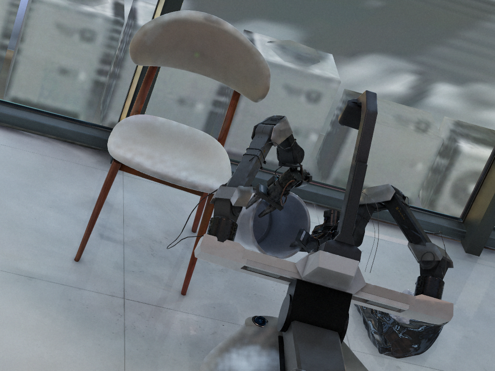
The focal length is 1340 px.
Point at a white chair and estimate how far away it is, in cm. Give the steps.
Location: (147, 148)
Edges: (112, 129), (229, 160)
Apparent span = √((229 − 112)² + (160 − 129)²) = 121 px
Physical span ≈ 40.2 cm
Depth = focal length × physical span / apparent span = 1340 × 40.2 / 121 = 445.2 cm
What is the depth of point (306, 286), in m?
3.93
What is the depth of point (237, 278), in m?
4.69
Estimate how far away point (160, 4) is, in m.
4.86
